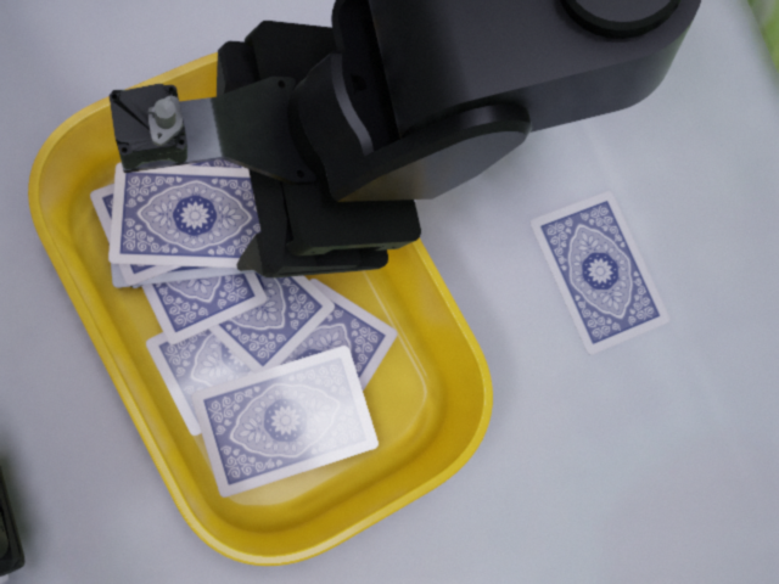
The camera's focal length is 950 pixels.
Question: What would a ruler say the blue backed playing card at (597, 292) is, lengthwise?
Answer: roughly 3.4 inches

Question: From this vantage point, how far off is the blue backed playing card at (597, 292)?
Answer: roughly 22.0 inches

